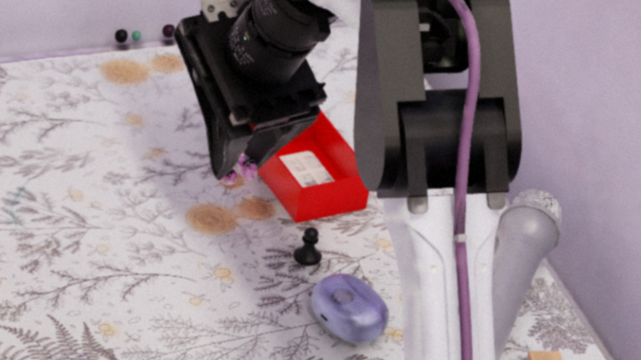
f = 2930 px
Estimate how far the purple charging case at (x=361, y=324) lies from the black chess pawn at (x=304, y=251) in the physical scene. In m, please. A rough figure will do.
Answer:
About 0.1 m apart.
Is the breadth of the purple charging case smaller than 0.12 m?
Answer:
yes
